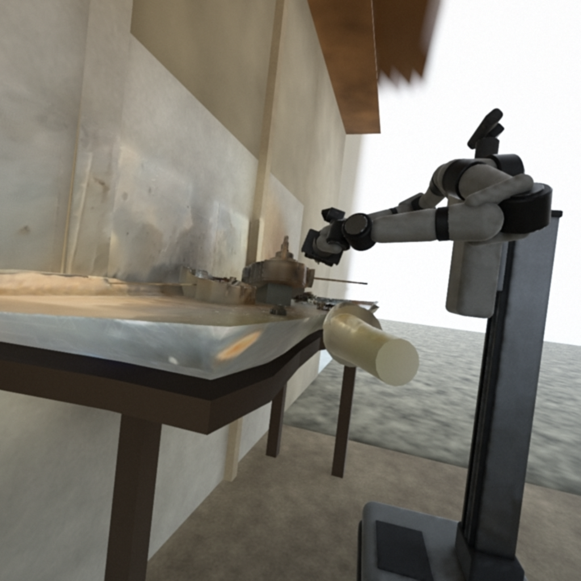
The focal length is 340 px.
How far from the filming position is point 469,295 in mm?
908

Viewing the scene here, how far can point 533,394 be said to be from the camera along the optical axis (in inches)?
35.64

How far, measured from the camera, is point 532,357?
35.67 inches

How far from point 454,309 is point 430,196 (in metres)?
0.503

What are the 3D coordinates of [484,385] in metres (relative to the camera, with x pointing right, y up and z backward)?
(0.556, -0.272, -0.973)

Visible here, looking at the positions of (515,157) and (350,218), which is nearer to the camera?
(350,218)

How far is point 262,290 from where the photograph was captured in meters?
1.113

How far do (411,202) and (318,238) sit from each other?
764 millimetres

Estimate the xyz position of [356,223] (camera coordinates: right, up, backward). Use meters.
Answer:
(0.133, 0.137, -0.690)

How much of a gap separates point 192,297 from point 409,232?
60.8 cm

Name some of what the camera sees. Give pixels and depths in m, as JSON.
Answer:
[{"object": "round metal housing", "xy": [291, 279], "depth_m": 1.031}]

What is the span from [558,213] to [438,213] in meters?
0.517

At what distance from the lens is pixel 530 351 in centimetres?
90.7

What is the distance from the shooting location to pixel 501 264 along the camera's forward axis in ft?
2.998

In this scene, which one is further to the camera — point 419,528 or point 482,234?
point 419,528

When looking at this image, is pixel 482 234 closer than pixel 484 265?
Yes

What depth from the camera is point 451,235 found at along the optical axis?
2.003 ft

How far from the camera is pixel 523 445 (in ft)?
2.987
